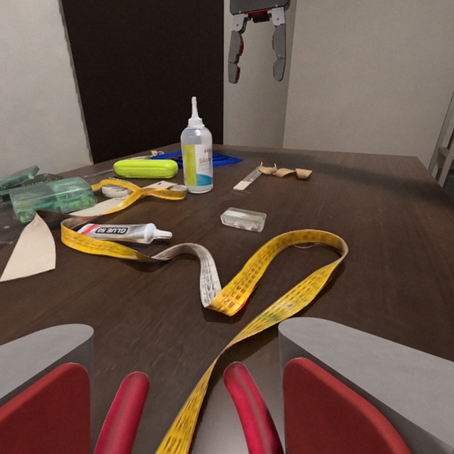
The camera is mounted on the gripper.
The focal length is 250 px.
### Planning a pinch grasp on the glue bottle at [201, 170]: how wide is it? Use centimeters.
Best guess: 5.6 centimeters.

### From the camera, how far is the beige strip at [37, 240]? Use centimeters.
About 31.7 centimeters.

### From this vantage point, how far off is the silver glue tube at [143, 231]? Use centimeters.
Somewhere near 30.0 centimeters.

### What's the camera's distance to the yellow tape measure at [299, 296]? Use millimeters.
It's 213 millimeters away.

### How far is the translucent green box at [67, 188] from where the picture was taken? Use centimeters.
Estimated at 41.6 centimeters.

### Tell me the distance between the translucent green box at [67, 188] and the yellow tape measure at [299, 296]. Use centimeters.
It's about 38.3 centimeters.

